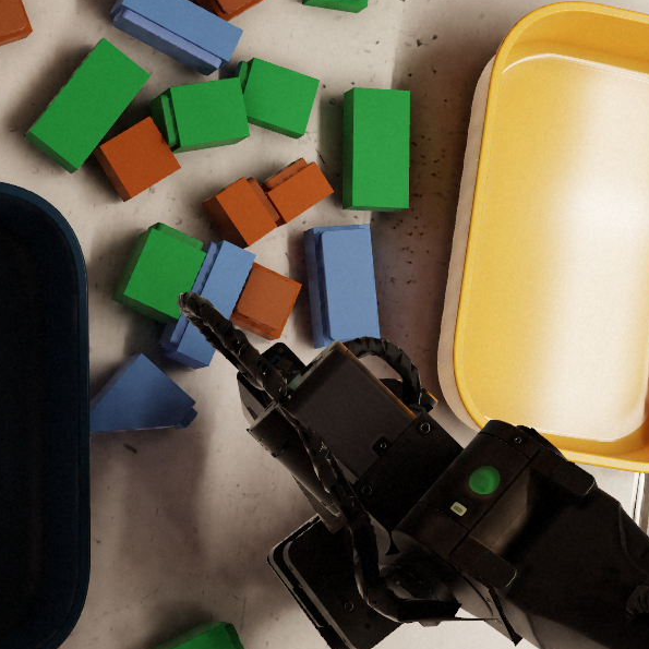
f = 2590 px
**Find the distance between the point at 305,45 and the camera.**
1.40 m

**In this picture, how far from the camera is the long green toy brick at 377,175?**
1.38 m

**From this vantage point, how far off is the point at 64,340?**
1.31 m

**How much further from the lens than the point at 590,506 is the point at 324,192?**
0.27 m

